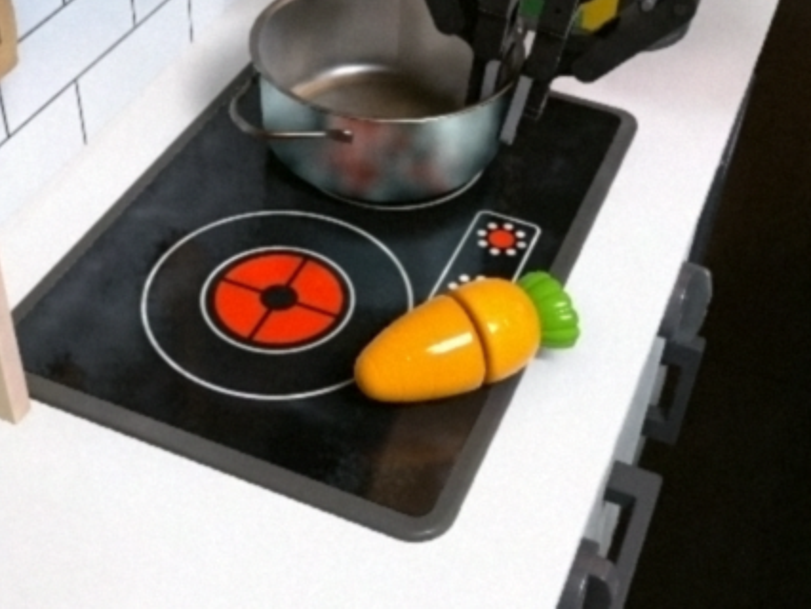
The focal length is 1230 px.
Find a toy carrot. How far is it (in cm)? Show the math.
Pixel: (429, 368)
Opposite edges: (361, 389), (475, 332)
Size in pixels = sqrt((475 - 361)^2 + (389 - 332)^2) = 127 px
Physical size: about 4.5 cm
Distance from the camera = focal length * physical size / size in pixels = 1230 * 4.5 / 127 = 43.6 cm
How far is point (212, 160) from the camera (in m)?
0.558
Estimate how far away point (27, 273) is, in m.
0.503
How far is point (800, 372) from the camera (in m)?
1.249
